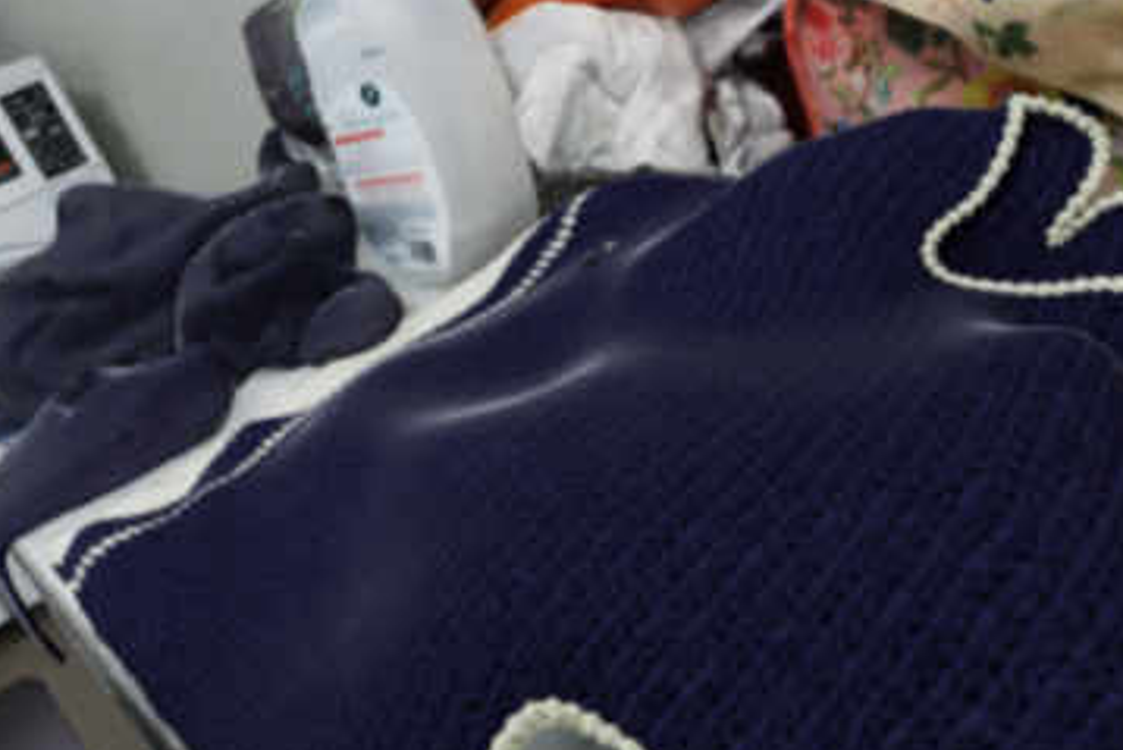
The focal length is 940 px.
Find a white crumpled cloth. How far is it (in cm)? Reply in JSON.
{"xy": [647, 111], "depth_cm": 68.6}
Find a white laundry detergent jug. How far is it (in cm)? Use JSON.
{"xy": [399, 95], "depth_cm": 65.3}
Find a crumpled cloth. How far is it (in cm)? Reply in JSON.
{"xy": [732, 117], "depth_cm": 71.1}
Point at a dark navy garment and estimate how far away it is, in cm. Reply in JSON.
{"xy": [252, 271], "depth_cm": 70.9}
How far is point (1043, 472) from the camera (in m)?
0.277
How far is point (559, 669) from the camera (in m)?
0.298
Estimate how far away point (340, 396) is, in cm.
56.8
